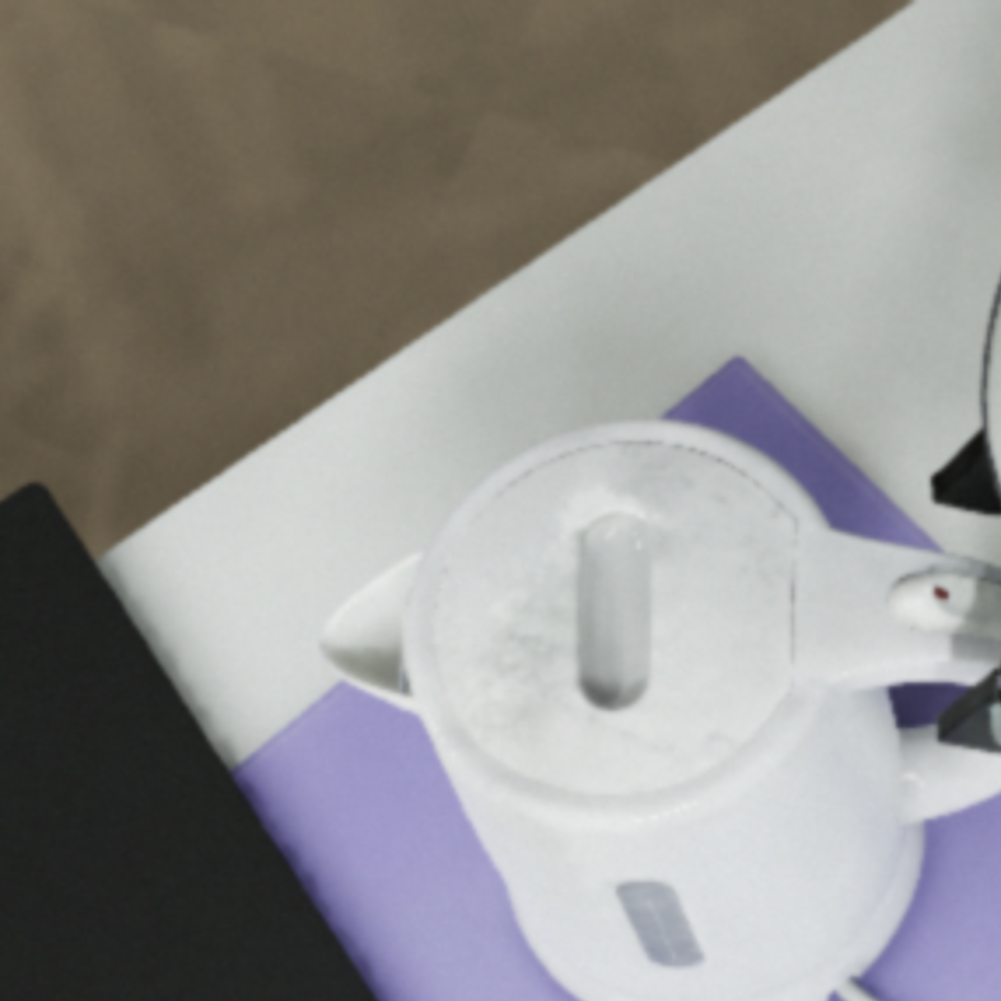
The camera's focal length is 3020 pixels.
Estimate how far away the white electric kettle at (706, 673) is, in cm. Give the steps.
Real span ≈ 14.1 cm
Endpoints: (495, 864), (860, 535)
Span in the image = √((860 - 495)² + (864 - 535)²) = 491 px
Depth = focal length × real span / span in the image = 3020 × 14.1 / 491 = 86.7 cm
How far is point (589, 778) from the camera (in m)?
0.796
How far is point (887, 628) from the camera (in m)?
0.807
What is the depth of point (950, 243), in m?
1.059
